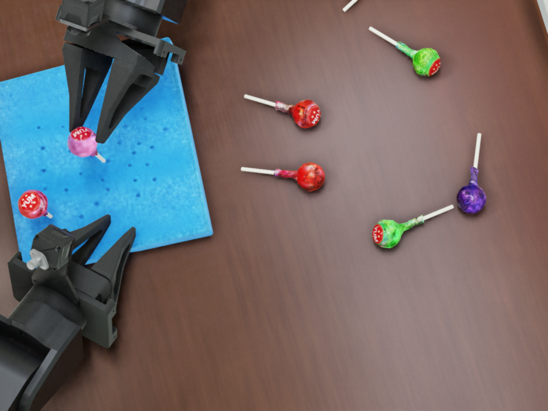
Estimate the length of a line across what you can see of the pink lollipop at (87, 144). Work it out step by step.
Real size ≈ 2.5 cm
Edges: (85, 157), (91, 129)
Size in pixels = √((91 − 85)² + (157 − 129)²) = 29 px
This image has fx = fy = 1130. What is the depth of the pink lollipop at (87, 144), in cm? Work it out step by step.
Depth = focal length × real size ÷ size in pixels = 1130 × 2.5 ÷ 29 = 97.4 cm
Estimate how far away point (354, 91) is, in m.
1.067
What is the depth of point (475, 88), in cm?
105.3
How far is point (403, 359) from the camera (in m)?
1.007
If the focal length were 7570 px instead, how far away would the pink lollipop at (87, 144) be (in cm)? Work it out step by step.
Depth = focal length × real size ÷ size in pixels = 7570 × 2.5 ÷ 29 = 652.6 cm
